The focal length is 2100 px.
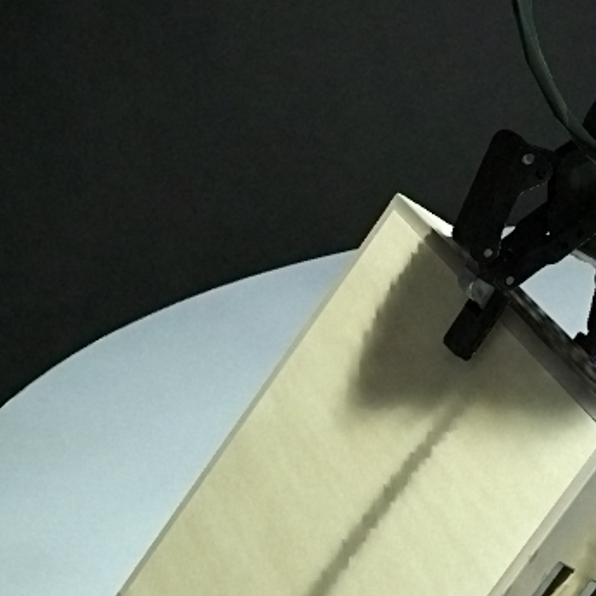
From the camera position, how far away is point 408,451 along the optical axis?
3.271ft

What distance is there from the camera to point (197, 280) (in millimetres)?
1847

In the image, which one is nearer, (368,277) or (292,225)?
(368,277)

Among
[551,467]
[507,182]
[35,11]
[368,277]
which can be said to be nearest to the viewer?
[551,467]

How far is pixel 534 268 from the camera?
3.212 ft

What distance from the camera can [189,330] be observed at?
5.222 ft

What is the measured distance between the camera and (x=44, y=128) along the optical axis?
1779 millimetres

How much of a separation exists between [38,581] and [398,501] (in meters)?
0.353

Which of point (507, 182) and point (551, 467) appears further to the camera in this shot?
point (507, 182)

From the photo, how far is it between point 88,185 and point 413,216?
740 millimetres

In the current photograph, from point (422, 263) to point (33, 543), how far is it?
366mm

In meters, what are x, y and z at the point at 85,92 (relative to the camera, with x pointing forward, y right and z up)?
(1.769, -0.179, 0.173)

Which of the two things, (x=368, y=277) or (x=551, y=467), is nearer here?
(x=551, y=467)

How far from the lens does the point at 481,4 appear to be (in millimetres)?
1772

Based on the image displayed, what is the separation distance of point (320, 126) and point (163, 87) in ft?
0.457

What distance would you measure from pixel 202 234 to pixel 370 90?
19.2 centimetres

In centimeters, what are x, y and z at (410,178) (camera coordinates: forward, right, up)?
(182.8, 9.8, 10.4)

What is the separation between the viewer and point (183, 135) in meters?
1.793

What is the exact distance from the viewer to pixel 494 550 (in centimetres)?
90.1

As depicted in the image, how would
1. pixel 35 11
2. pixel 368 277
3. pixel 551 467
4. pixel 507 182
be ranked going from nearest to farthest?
pixel 551 467, pixel 507 182, pixel 368 277, pixel 35 11

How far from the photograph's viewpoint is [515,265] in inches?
38.41

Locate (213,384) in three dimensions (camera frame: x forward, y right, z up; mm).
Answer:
(1505, -61, -62)

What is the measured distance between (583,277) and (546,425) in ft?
2.496
